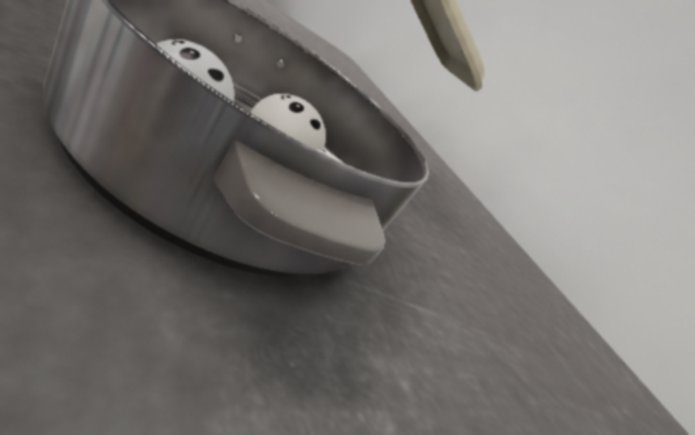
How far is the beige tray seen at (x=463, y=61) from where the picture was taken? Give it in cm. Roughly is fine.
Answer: 48 cm
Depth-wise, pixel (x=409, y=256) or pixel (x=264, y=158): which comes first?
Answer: pixel (x=264, y=158)
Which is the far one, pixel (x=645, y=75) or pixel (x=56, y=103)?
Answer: pixel (x=645, y=75)
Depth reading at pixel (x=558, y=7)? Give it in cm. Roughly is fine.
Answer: 72 cm
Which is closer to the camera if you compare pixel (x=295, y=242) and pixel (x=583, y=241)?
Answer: pixel (x=295, y=242)
